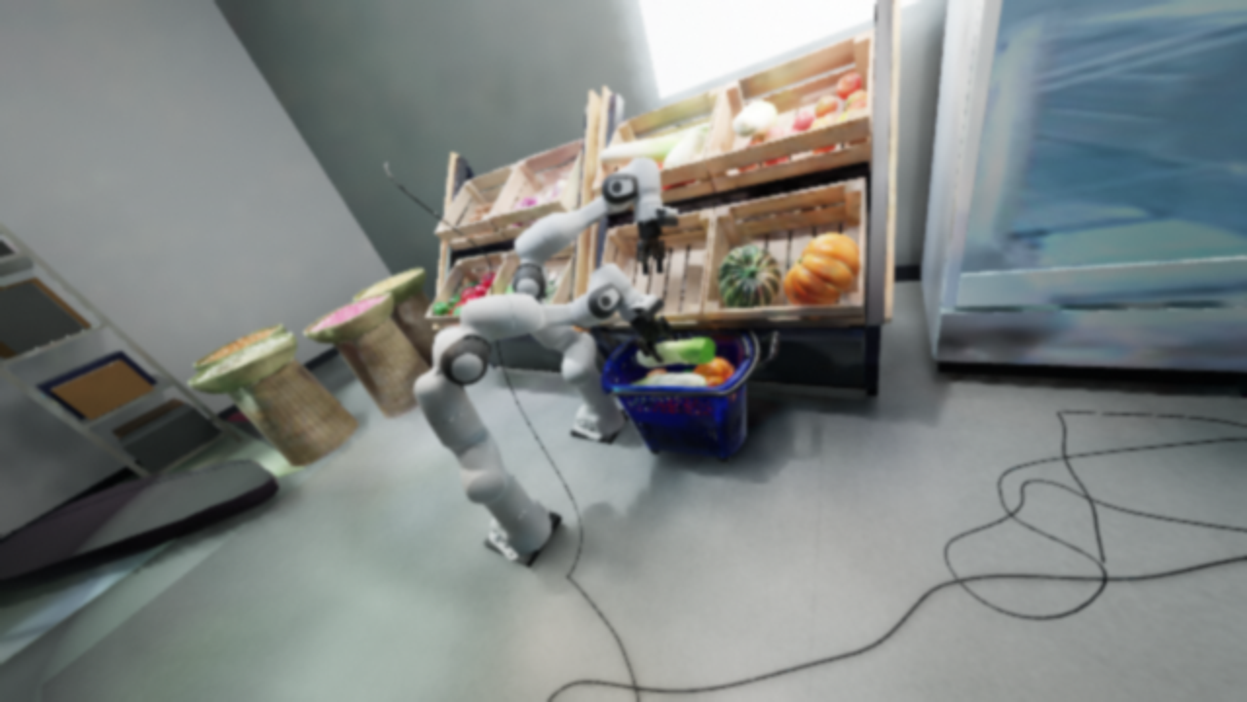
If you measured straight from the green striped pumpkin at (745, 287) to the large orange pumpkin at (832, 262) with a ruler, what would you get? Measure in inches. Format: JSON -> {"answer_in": 9.2}
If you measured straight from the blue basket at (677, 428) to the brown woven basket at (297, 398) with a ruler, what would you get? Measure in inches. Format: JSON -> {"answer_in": 78.9}
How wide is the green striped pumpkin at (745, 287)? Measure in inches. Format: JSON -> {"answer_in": 7.0}
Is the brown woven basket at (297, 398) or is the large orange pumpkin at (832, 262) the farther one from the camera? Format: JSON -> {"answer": "brown woven basket"}
